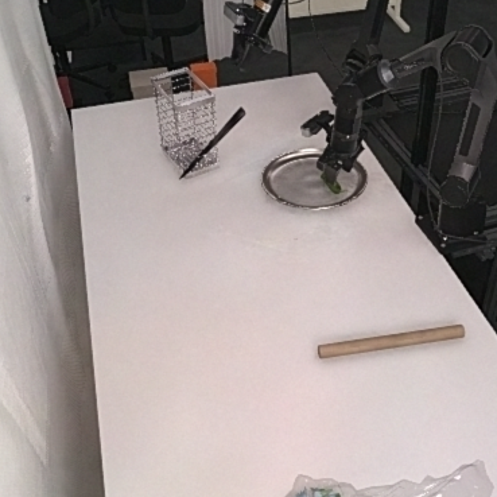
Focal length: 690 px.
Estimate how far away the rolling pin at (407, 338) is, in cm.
130.5
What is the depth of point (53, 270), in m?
1.59
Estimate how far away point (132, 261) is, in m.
1.50
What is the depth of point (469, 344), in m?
1.30
